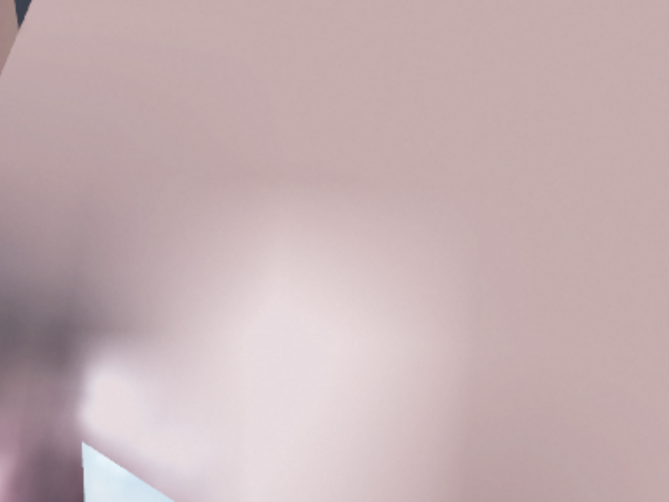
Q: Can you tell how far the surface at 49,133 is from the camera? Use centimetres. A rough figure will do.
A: 103
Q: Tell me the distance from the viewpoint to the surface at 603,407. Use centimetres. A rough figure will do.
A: 96
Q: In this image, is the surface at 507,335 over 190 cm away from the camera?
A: No
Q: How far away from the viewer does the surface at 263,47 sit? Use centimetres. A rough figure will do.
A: 105
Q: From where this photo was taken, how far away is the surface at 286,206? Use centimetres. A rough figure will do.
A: 101
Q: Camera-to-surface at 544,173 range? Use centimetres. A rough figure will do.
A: 102
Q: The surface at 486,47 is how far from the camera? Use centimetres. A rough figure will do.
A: 105
